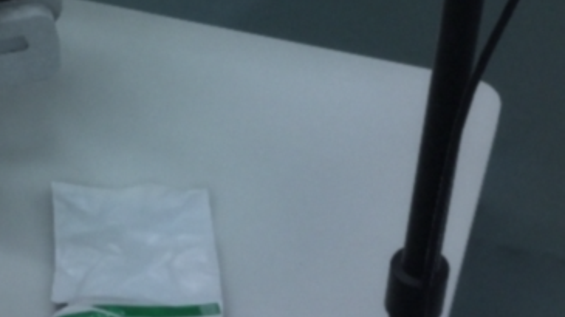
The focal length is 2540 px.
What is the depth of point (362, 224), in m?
1.986
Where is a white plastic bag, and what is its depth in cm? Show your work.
Location: (102, 262)
Edges: (55, 267), (219, 270)
Apparent size = sqrt((219 - 55)**2 + (270 - 267)**2) = 164 px
Physical size ~ 12.5 cm
Depth = focal length * physical size / apparent size = 2540 * 12.5 / 164 = 193.6 cm
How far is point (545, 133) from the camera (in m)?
3.144
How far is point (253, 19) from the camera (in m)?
3.290
